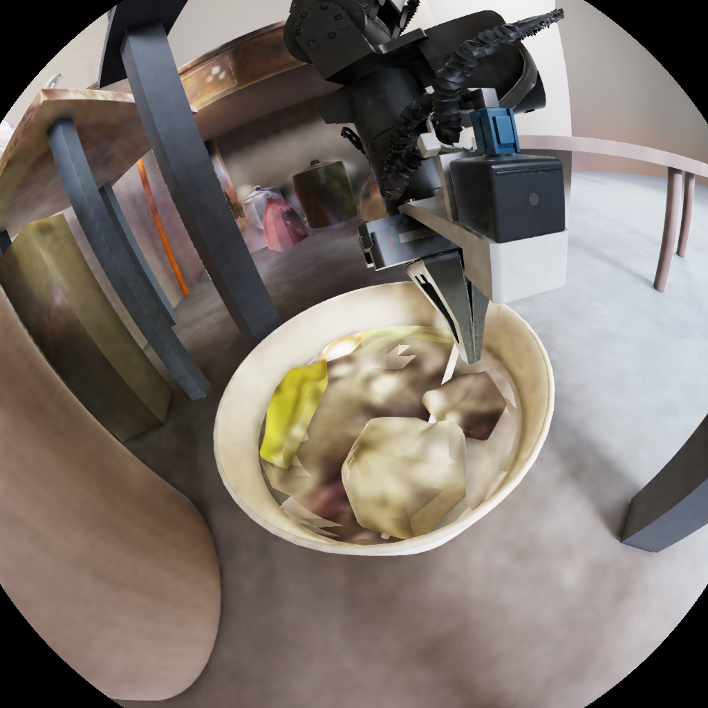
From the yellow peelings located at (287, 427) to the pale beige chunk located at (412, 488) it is 4 in.
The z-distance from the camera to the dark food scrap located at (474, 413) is 6 in.
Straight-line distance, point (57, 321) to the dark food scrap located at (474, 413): 20 in.
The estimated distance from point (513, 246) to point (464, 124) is 4 in.
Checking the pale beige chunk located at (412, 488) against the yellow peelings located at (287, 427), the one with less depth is the pale beige chunk.
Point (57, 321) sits 10 in from the camera.
